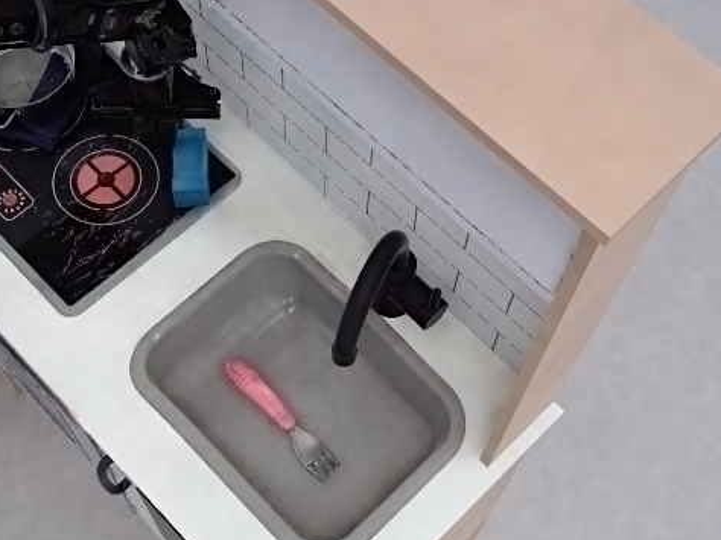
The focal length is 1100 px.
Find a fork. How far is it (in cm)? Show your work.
Position in the image: (273, 405)
Opposite edges: (225, 362), (316, 459)
Size in the image = sqrt((316 - 225)**2 + (459 - 362)**2) = 133 px
Real size ~ 11.4 cm
Distance = focal length * real size / size in the image = 1100 * 11.4 / 133 = 94.3 cm
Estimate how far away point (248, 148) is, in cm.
97.5
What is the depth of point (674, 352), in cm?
165.2
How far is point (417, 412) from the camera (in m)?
0.93
